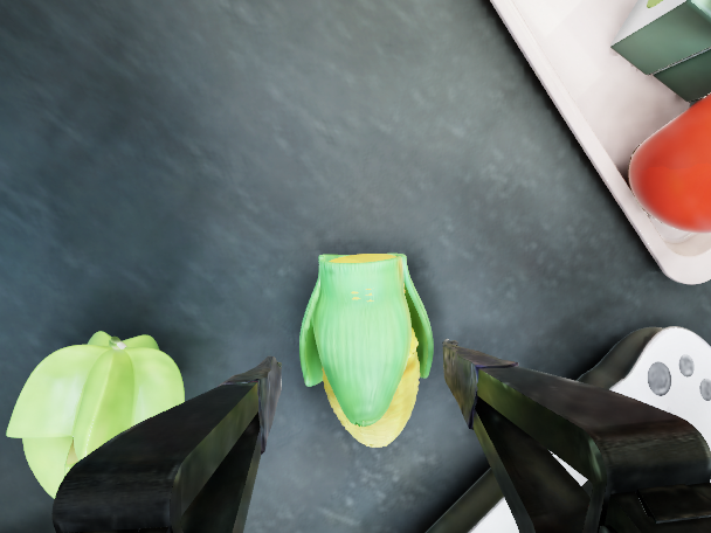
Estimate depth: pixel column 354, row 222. about 16.7 centimeters
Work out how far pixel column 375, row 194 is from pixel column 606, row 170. about 9.6 centimeters
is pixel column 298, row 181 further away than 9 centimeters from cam yes
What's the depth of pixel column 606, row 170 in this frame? about 16.2 centimeters
